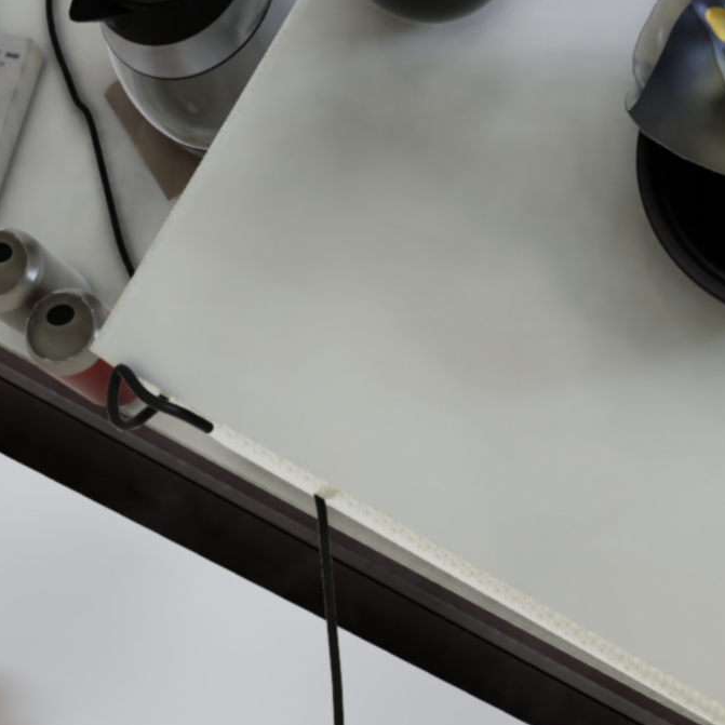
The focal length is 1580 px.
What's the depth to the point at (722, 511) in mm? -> 821
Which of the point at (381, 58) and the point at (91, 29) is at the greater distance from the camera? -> point at (91, 29)
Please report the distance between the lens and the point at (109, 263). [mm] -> 1272
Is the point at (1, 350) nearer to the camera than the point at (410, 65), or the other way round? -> point at (410, 65)
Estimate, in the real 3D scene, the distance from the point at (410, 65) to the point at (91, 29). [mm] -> 495
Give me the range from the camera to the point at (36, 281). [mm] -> 1156
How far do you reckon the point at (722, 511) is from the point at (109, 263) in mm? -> 616
